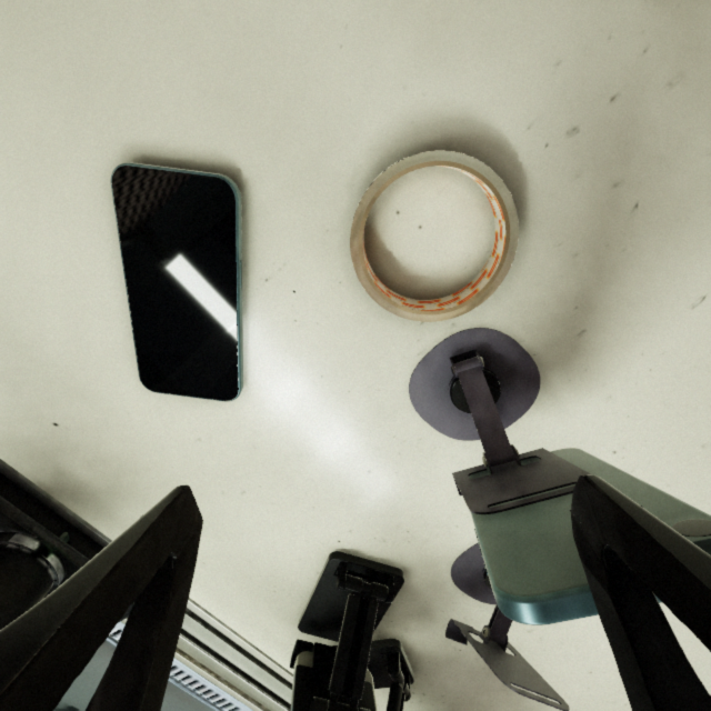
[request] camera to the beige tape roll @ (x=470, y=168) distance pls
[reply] Approximately 0.199m.
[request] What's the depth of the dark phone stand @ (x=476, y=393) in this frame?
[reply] Approximately 0.247m.
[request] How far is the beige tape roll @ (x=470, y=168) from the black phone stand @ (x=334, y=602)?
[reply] Approximately 0.370m.
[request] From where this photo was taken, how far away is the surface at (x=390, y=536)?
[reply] Approximately 0.340m.
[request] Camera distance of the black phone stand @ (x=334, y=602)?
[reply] Approximately 0.368m.
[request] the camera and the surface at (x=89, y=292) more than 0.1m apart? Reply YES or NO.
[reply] YES.
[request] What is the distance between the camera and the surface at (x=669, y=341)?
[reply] Approximately 0.254m.
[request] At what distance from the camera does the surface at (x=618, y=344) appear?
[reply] Approximately 0.257m.
